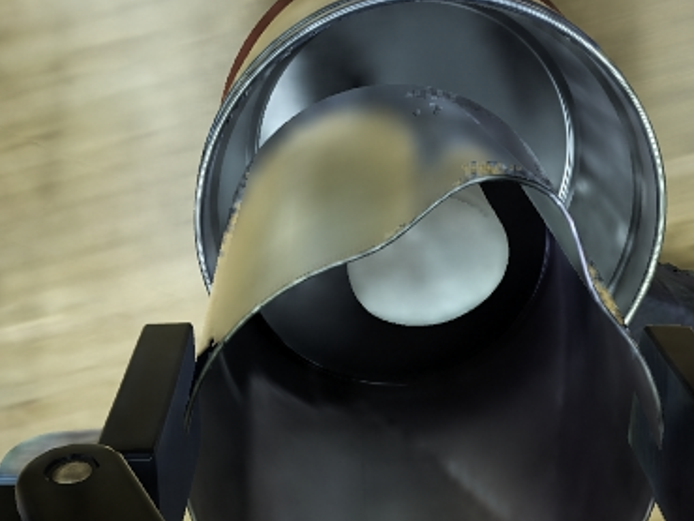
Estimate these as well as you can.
What depth does the camera see the spot at (119, 282) at? I need it in cm. Round it. Reply in plain English.
=> Approximately 34 centimeters.
Depth-wise, which is further back, the spot at (66, 229) or the spot at (546, 484)? Reply in plain English.
=> The spot at (66, 229) sits farther back.
What's the distance from my viewpoint to the spot at (411, 358)? I need it in cm. Round it. Reply in plain English.
=> Estimated at 23 centimeters.
